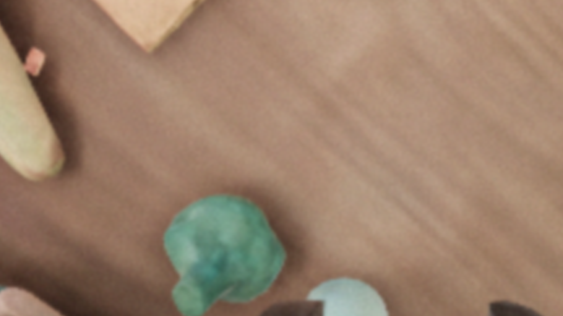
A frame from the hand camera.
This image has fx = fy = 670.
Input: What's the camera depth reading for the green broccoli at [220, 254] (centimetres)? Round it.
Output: 27 centimetres.
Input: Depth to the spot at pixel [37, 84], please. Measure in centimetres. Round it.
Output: 30 centimetres.
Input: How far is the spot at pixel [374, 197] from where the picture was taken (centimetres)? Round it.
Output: 29 centimetres.
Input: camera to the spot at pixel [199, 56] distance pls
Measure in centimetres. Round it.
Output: 29 centimetres.
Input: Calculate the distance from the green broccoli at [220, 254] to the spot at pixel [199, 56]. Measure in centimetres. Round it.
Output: 8 centimetres.
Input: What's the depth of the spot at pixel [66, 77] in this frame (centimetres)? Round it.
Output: 30 centimetres.
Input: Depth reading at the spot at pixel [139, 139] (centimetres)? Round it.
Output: 30 centimetres.
